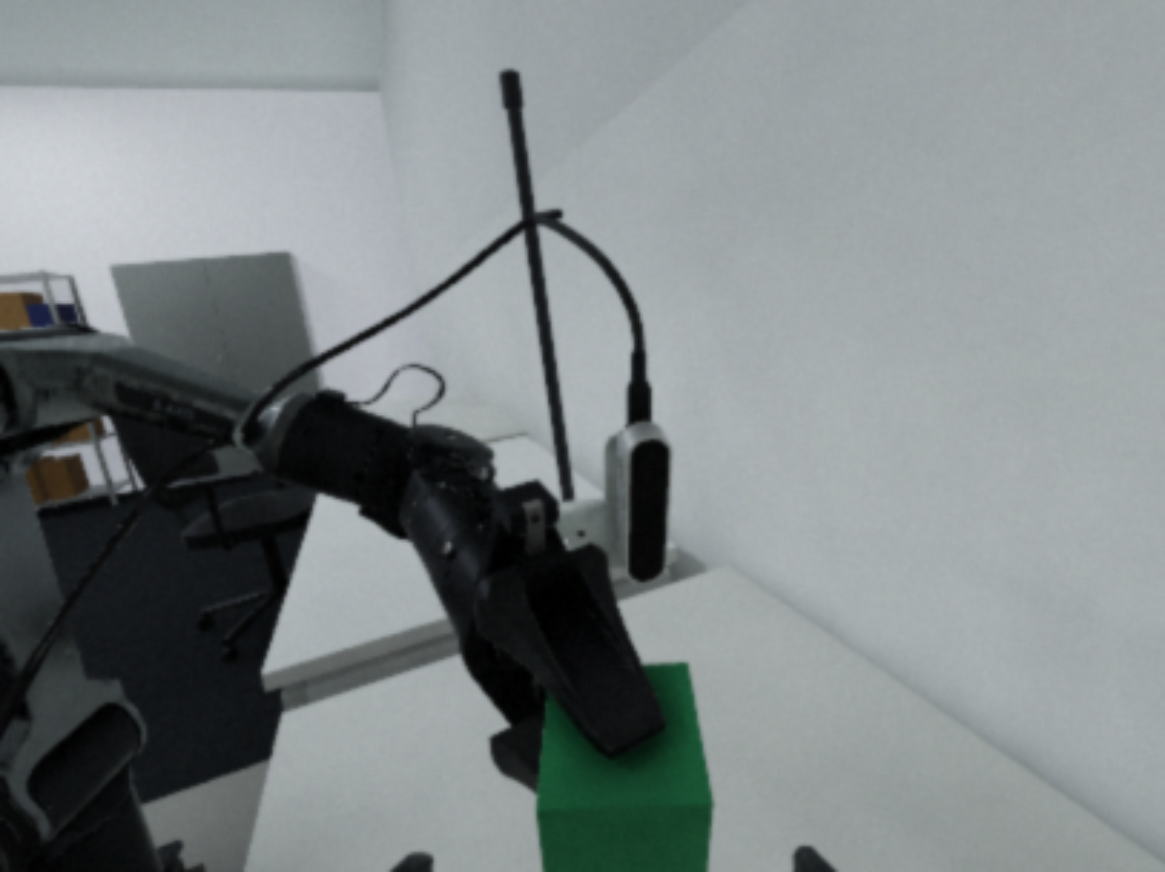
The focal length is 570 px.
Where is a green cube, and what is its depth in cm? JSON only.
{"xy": [604, 853], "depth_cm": 16.7}
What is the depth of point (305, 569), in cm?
101.7
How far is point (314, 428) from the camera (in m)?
0.331
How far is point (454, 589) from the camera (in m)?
0.254
